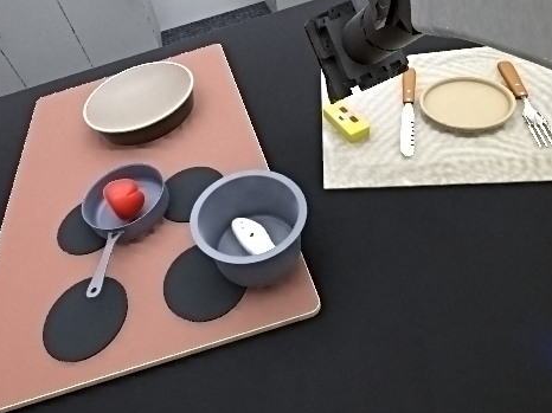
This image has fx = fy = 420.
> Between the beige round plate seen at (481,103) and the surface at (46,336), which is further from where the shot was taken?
The beige round plate seen at (481,103).
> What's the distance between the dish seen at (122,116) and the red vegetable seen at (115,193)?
9.3 inches.
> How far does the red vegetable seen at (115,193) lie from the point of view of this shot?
21.0 inches.
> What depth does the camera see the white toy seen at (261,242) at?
19.6 inches.
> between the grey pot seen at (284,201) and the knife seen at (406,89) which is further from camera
The knife.
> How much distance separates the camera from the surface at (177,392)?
17.2 inches.
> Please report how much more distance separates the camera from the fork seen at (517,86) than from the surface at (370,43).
8.2 inches.
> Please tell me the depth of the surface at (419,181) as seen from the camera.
21.9 inches.
